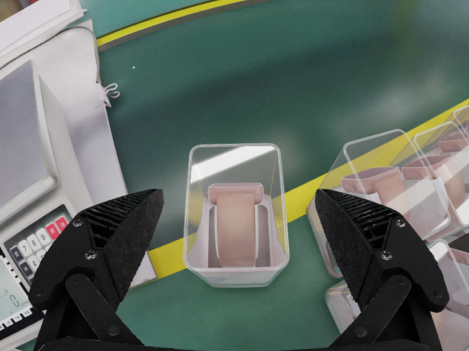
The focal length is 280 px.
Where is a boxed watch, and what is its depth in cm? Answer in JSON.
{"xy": [256, 245], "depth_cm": 16.0}
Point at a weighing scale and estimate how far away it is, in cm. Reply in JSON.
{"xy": [1, 161], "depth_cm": 21.7}
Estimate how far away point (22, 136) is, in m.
0.232
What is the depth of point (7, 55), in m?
0.478
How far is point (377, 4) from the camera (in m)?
0.579
